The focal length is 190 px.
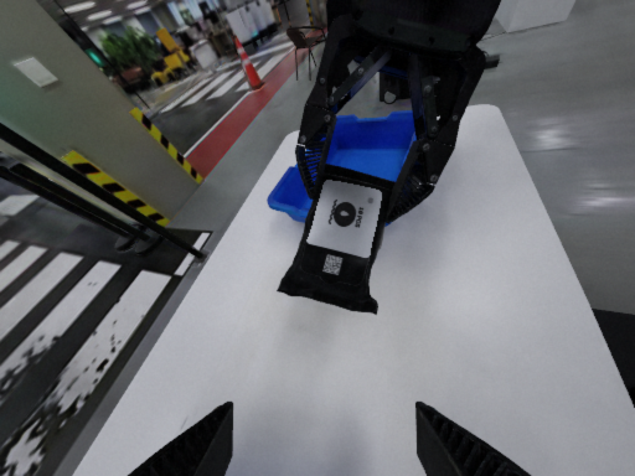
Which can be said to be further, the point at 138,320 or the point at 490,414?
the point at 138,320

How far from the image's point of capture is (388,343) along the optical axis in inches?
9.91

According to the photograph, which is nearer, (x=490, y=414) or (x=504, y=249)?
(x=490, y=414)

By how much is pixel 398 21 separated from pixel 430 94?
46mm

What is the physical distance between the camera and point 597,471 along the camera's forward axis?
0.529ft

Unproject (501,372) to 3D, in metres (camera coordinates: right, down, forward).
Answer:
(0.202, 0.148, 0.209)

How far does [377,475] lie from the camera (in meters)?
0.192

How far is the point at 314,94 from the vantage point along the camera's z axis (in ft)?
0.469

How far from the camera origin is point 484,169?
36.7 cm

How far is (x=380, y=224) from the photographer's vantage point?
16.7 cm

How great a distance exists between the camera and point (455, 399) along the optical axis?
0.679ft

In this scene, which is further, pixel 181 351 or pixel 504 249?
pixel 181 351

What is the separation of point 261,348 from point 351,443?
159mm

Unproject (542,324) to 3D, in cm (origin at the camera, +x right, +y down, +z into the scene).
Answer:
(26.2, 10.0, 22.2)

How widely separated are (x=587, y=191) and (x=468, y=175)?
1.346 meters

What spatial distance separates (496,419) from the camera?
192mm

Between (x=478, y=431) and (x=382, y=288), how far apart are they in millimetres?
167
